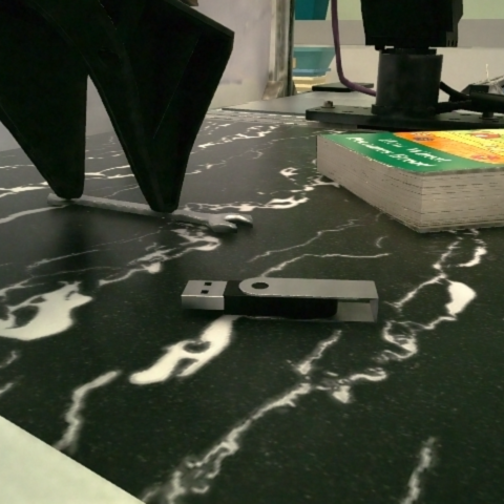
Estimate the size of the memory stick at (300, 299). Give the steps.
True size: about 5.8 cm
Endpoints: (181, 296), (378, 302)
Apparent size = sqrt((378 - 181)^2 + (302 - 296)^2) = 197 px
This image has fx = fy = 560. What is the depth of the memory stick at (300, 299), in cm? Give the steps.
Distance = focal length * true size / apparent size = 560 * 5.8 / 197 = 16.5 cm
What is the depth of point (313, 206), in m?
0.285
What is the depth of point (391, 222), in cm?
26.1
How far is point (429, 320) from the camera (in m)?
0.168
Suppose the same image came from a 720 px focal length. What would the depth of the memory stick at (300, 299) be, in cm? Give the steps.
Distance = focal length * true size / apparent size = 720 * 5.8 / 197 = 21.2 cm
